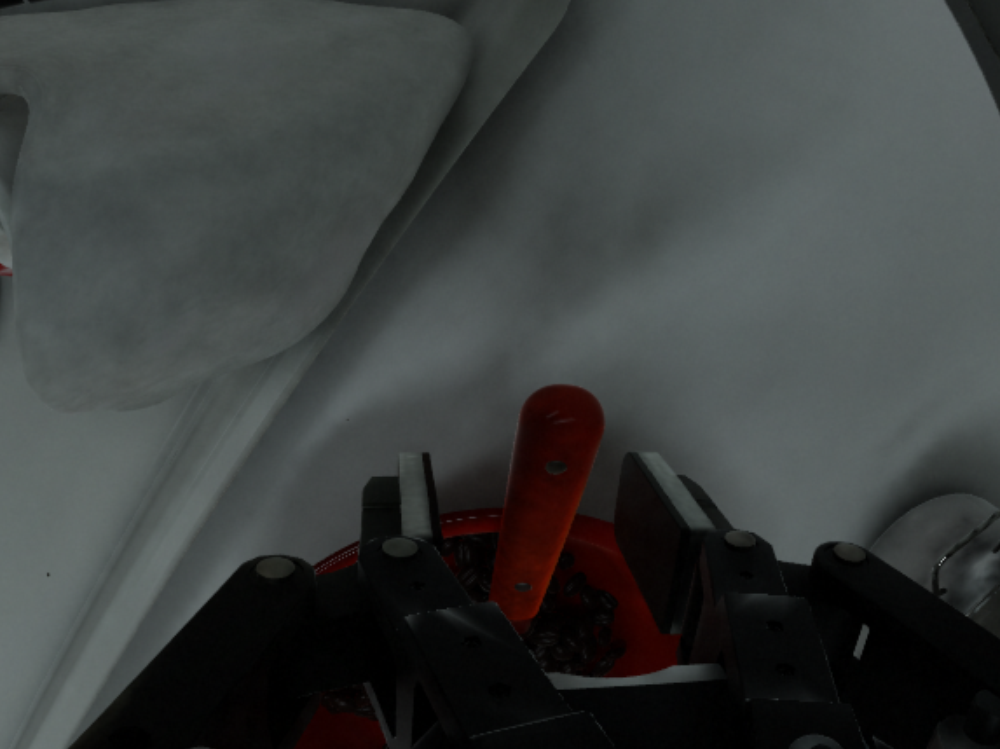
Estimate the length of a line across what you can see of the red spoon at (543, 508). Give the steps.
True size ≈ 1.7 cm
Endpoints: (504, 497), (573, 517)
Size in the image = √((573 − 504)² + (517 − 497)²) = 72 px
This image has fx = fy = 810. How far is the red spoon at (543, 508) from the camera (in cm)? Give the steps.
Distance = focal length × true size ÷ size in the image = 810 × 1.7 ÷ 72 = 19.1 cm
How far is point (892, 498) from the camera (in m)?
0.27
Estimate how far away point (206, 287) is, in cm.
15.8
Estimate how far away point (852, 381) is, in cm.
25.6
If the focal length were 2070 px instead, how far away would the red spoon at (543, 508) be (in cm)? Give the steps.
Distance = focal length × true size ÷ size in the image = 2070 × 1.7 ÷ 72 = 48.9 cm
